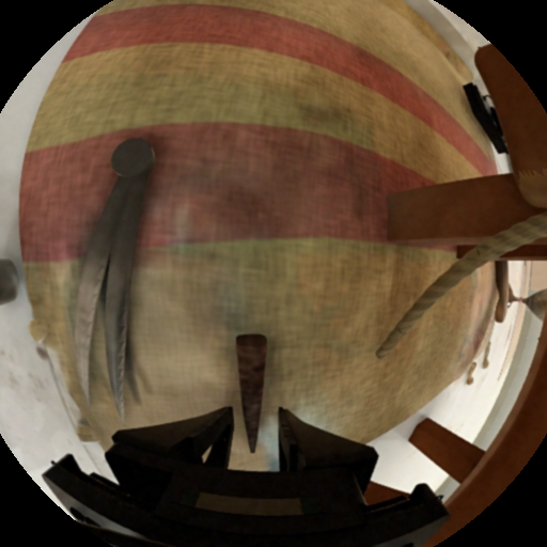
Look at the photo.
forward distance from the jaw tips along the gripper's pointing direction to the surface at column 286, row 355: 0.5 inches.
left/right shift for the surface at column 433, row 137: Right 7.4 inches.
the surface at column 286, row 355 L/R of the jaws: Right.
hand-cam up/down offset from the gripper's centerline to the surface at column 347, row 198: Up 5.3 inches.
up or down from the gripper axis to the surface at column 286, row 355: Up.
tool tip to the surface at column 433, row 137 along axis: 1.8 inches.
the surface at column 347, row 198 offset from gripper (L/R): Right 2.3 inches.
